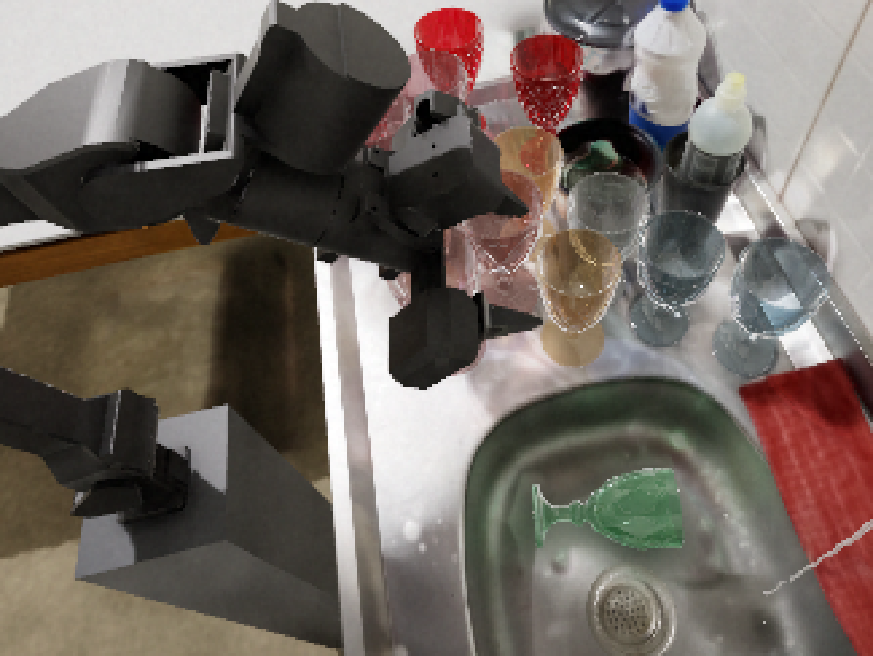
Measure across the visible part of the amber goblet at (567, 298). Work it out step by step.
True size ≈ 6.4 cm
Edges: (542, 298), (611, 298)
Size in pixels = 611 - 542 = 69 px
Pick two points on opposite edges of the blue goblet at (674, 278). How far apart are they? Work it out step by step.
True size ≈ 7.1 cm
Edges: (636, 275), (713, 282)
Size in pixels = √((713 - 636)² + (282 - 275)²) = 77 px
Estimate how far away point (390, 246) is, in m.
0.364
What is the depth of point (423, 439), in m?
0.655
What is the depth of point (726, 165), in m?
0.633
